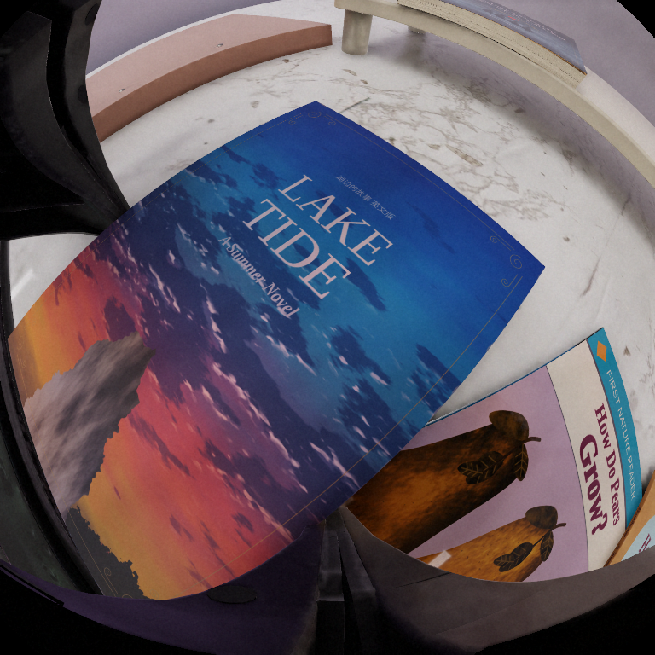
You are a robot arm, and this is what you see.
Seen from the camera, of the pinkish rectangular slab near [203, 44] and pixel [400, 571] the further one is the pinkish rectangular slab near [203, 44].
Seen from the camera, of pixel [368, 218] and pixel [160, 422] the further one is pixel [368, 218].
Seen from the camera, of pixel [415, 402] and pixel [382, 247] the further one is pixel [382, 247].
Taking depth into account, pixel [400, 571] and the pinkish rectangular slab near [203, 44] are 15 inches apart.
